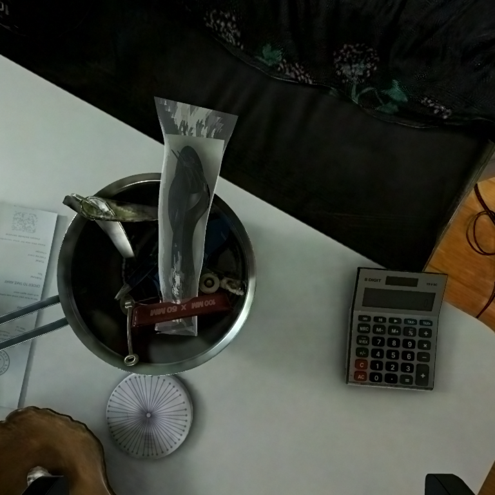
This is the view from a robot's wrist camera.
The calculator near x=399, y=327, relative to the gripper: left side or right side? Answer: Going by the photo, right.
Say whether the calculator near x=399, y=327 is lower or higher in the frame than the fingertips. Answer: The calculator near x=399, y=327 is higher in the frame.
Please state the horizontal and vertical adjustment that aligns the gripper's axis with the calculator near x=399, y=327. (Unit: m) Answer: Aligning the claw with the calculator near x=399, y=327 in gripper coordinates takes 0.177 meters to the right and 0.043 meters down.
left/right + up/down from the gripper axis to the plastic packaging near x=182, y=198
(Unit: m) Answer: Move the gripper 0.052 meters to the left and 0.095 meters up.
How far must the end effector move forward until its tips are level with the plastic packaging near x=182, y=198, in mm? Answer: Approximately 141 millimeters.
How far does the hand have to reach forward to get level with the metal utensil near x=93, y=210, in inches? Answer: About 5.8 inches.
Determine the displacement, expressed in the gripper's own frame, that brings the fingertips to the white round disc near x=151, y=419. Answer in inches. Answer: The TCP reaches the white round disc near x=151, y=419 after a tool-frame translation of 4.5 inches to the left, 6.1 inches down and 9.1 inches forward.
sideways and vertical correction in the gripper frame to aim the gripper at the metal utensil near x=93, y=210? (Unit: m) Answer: The sideways and vertical offset from the gripper's axis to the metal utensil near x=93, y=210 is 0.127 meters to the left and 0.085 meters up.
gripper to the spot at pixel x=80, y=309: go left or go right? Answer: I'm going with left.
